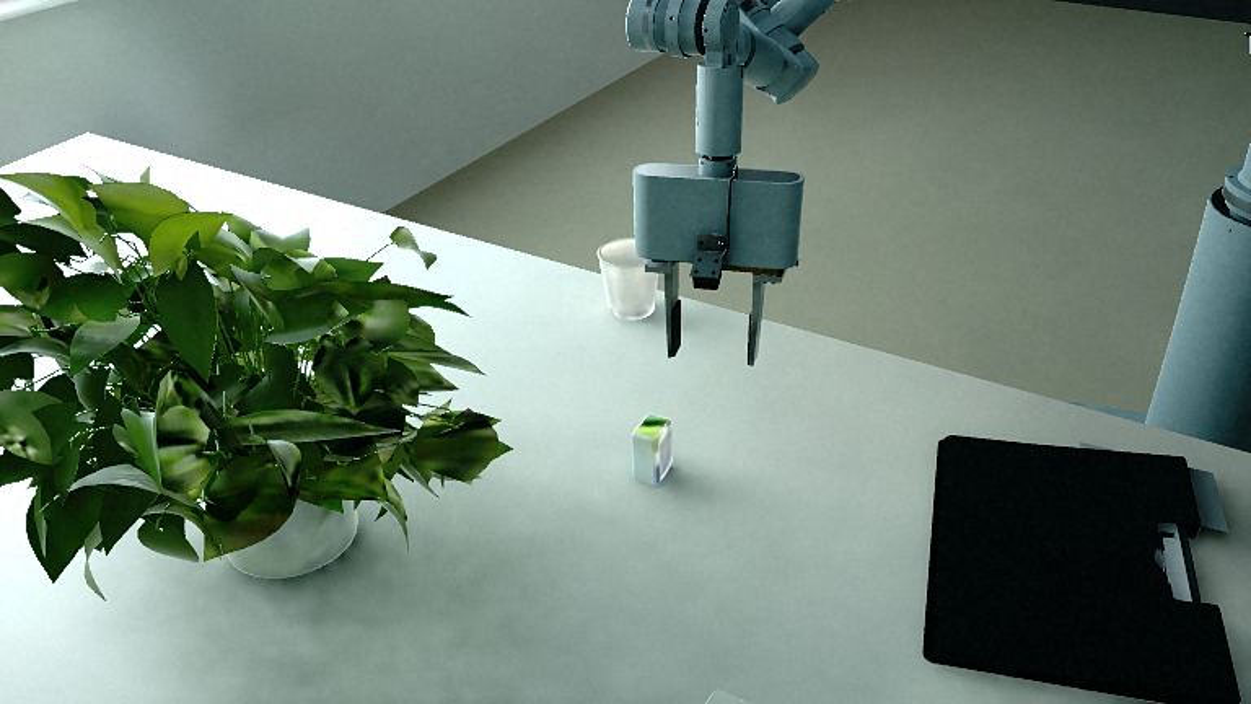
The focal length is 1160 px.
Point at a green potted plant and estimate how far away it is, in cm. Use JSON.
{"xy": [261, 434], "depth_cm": 96.0}
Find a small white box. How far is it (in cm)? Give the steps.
Position in the image: (649, 435)
Opposite edges: (652, 413), (652, 484)
Size in pixels = 484 - 413 = 71 px
Real size ~ 7.3 cm
Depth = focal length * real size / size in pixels = 1160 * 7.3 / 71 = 119.3 cm
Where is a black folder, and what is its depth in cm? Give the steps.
Position in the image: (1002, 528)
Opposite edges: (930, 557), (1197, 582)
Size in pixels = sqrt((1197 - 930)**2 + (582 - 557)**2) = 268 px
Real size ~ 23.7 cm
Depth = focal length * real size / size in pixels = 1160 * 23.7 / 268 = 102.6 cm
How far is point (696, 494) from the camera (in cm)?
119.3
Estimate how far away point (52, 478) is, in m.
0.947
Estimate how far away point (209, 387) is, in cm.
100.1
